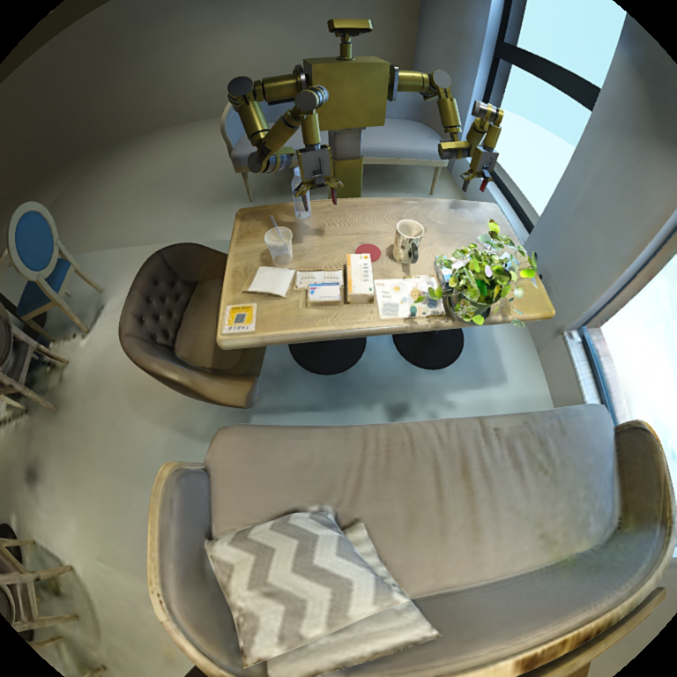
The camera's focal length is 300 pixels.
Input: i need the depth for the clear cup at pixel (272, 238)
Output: 89.5 cm
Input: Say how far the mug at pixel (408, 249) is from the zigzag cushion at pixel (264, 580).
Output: 103.8 cm
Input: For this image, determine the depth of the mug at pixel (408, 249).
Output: 92.4 cm
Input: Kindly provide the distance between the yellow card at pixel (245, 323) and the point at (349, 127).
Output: 87.7 cm
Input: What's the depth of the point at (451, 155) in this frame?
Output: 103.0 cm
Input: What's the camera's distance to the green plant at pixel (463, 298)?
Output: 81.0 cm
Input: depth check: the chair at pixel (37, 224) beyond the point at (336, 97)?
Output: Yes
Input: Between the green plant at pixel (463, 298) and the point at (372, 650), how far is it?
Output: 97.8 cm
